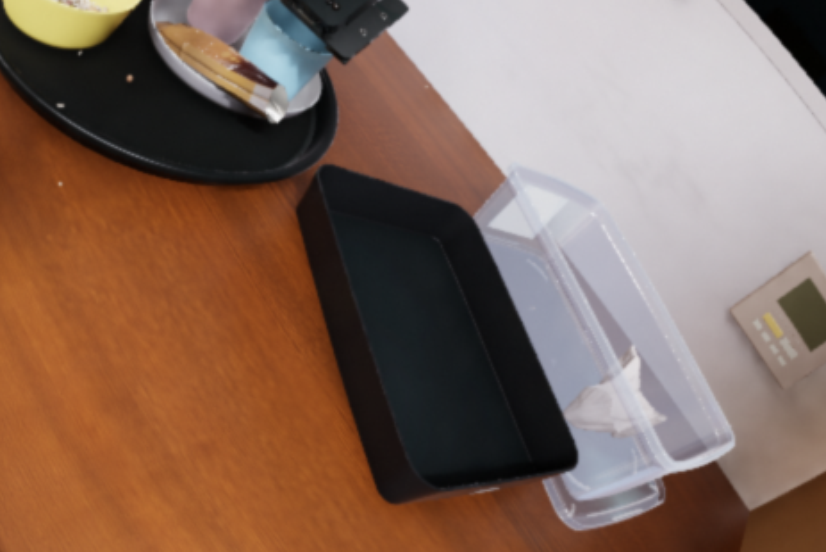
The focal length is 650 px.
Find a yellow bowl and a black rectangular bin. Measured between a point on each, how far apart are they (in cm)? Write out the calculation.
Yellow bowl: pixel (45, 22), depth ≈ 38.2 cm
Black rectangular bin: pixel (459, 349), depth ≈ 55.0 cm
Difference in the image plane ≈ 38.6 cm
Depth difference = 55.0 − 38.2 = 16.8 cm
Distance = √(difference in the image plane² + depth difference²) = √(38.6² + 16.8²) = 42.1 cm
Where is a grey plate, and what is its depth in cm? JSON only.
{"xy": [165, 8], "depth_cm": 53.1}
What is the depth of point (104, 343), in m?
0.327
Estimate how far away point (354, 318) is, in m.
0.427
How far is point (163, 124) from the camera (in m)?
0.453
